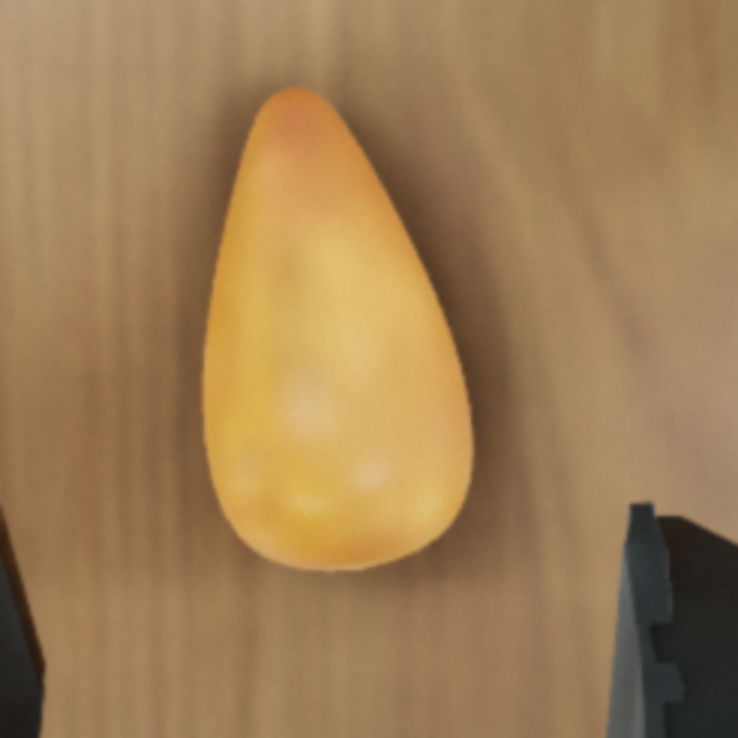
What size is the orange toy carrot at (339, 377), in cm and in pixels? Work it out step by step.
Actual span: about 5.4 cm
Opposite edges: (339, 117), (339, 569)
Apparent span = 569 - 117 = 452 px
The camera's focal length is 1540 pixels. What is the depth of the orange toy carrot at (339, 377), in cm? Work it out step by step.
Distance = focal length * actual span / apparent span = 1540 * 5.4 / 452 = 18.4 cm
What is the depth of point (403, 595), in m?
0.21
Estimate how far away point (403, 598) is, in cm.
20.7
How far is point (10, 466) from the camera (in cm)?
20.3
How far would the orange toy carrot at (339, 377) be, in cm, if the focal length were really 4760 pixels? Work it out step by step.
Distance = focal length * actual span / apparent span = 4760 * 5.4 / 452 = 56.9 cm
